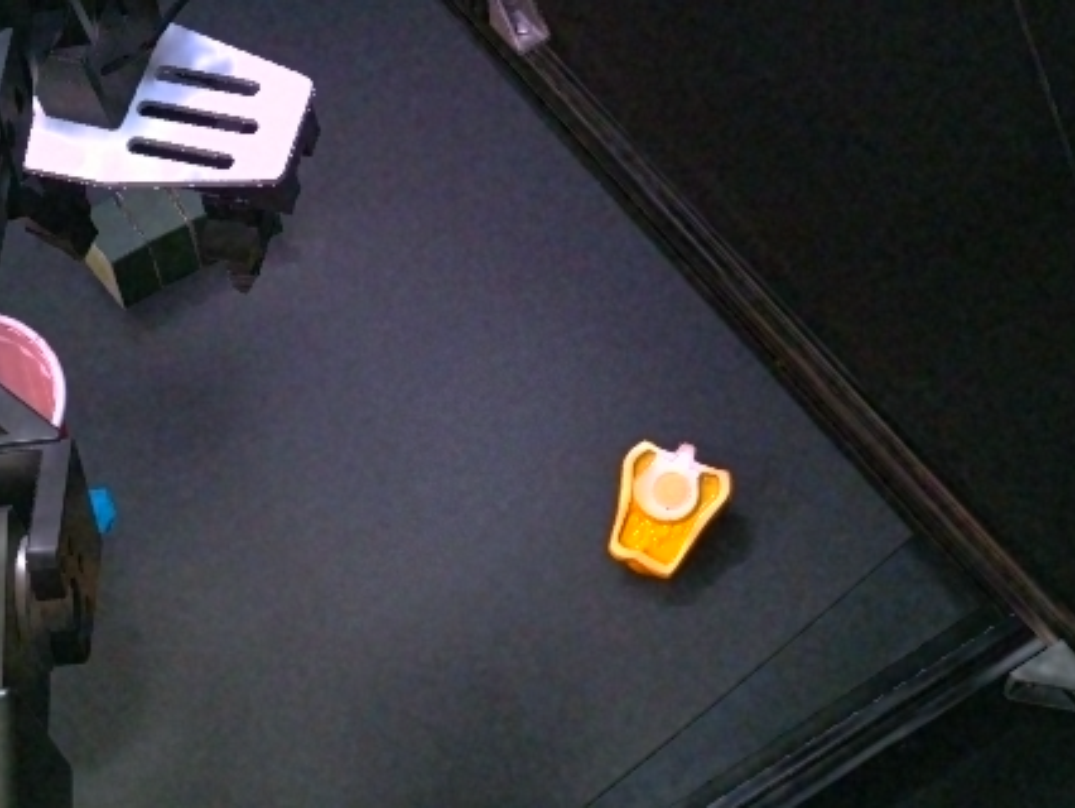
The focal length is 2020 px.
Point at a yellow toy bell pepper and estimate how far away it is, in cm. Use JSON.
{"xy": [682, 498], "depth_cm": 89.2}
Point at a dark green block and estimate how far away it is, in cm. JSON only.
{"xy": [124, 263], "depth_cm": 97.0}
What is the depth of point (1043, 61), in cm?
69.1
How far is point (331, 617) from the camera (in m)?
0.896
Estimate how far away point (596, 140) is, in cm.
101.5
